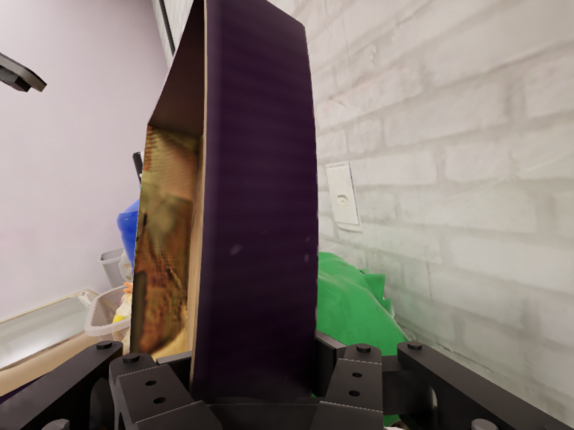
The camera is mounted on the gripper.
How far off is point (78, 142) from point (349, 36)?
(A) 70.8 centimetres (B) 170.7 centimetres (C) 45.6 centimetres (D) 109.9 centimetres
(B)

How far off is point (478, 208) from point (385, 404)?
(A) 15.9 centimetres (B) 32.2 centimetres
(B)

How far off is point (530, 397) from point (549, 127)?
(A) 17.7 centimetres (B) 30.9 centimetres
(B)

